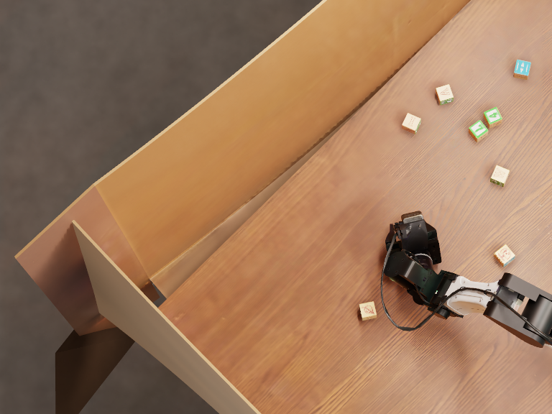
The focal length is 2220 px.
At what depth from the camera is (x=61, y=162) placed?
17.550ft

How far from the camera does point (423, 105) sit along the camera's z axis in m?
4.574

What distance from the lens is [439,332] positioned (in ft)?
14.624

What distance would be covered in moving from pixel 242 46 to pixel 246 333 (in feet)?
3.678

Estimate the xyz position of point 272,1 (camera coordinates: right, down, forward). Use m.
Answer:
(-0.010, -0.501, 5.418)

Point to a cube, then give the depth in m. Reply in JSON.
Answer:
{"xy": [492, 118], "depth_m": 4.528}

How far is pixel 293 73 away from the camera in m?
4.067

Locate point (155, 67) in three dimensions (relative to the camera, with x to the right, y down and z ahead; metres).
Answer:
(-0.292, -0.339, 5.394)

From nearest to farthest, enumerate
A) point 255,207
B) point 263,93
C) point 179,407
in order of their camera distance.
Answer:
point 263,93 → point 255,207 → point 179,407

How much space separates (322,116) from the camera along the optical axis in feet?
14.601

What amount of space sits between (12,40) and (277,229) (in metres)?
1.201

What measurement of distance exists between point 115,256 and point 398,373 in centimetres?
63.3

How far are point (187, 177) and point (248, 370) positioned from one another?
0.515 meters

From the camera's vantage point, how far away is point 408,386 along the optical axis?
4434 millimetres

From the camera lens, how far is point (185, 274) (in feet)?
15.157

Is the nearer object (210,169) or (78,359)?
(210,169)

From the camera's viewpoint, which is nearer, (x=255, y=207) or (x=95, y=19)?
(x=255, y=207)

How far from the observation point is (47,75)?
540.5 centimetres
